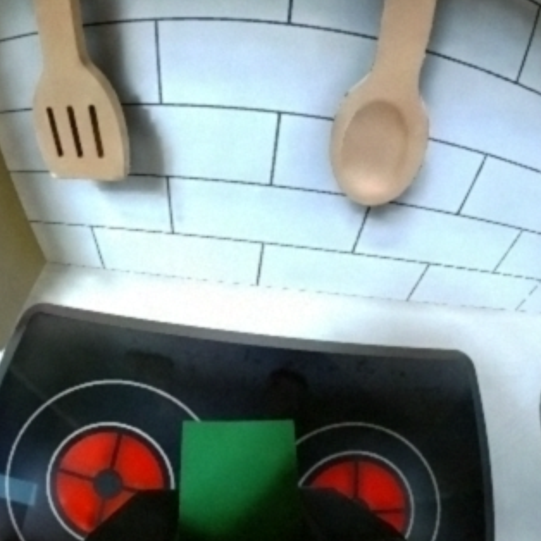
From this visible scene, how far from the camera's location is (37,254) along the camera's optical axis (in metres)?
0.20

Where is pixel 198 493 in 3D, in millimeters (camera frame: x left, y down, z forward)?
(14, 48, 66)

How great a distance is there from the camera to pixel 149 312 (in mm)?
196

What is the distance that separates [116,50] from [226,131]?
5.8cm

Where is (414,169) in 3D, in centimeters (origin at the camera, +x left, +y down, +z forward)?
(-5.3, -3.6, 12.0)

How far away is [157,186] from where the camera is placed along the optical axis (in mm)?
165

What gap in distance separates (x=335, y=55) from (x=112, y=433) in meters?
0.19

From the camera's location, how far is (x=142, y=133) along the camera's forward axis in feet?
0.47

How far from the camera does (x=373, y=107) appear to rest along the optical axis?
0.11 m

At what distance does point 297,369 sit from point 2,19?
21.8cm

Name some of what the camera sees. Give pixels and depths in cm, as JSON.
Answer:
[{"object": "wooden spoon", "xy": [383, 145], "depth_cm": 12.2}, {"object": "wooden slotted spatula", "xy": [73, 97], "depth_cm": 10.7}]

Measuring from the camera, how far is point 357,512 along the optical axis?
0.07 m

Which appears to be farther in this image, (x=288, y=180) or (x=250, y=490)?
(x=288, y=180)

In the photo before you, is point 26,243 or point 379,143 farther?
point 26,243

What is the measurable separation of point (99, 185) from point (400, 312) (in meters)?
0.19

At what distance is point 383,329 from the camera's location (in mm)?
207

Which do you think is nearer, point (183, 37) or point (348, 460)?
point (183, 37)

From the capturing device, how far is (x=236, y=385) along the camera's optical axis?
0.17 m
